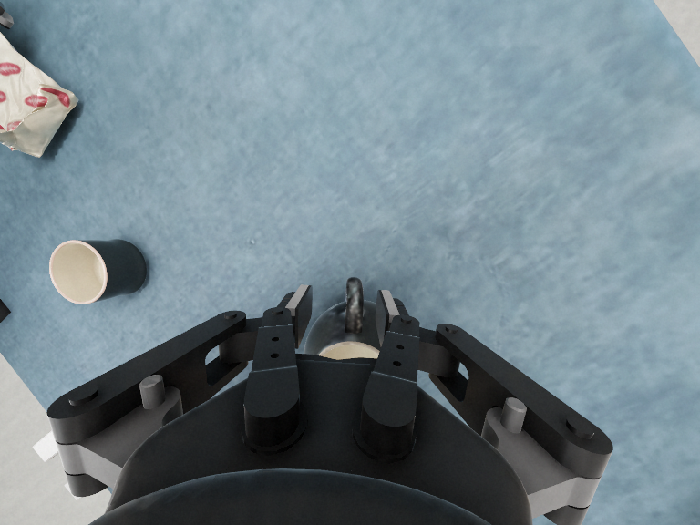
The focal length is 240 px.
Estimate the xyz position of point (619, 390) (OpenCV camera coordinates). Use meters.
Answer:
(0.235, 0.112, 0.213)

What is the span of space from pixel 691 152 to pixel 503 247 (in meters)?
0.150

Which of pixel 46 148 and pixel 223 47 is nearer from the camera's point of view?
pixel 223 47

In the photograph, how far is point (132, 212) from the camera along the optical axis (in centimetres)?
24.4

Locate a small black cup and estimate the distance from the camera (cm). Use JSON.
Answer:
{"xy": [73, 263], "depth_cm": 23.0}

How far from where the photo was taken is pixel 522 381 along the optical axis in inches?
2.98

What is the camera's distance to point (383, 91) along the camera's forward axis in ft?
0.677

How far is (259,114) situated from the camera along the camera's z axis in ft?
0.721

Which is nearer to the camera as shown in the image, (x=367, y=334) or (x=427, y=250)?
(x=367, y=334)

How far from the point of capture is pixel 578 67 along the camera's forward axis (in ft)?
0.620

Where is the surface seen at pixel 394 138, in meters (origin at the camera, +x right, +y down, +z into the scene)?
(0.038, -0.107, 0.209)

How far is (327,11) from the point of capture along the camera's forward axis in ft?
0.669

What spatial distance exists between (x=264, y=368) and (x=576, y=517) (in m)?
0.085

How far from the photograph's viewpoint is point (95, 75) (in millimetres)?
233

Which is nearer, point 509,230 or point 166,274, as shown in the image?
point 509,230

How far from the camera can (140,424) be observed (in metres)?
0.063

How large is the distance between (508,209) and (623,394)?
0.191 m

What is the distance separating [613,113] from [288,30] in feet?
0.891
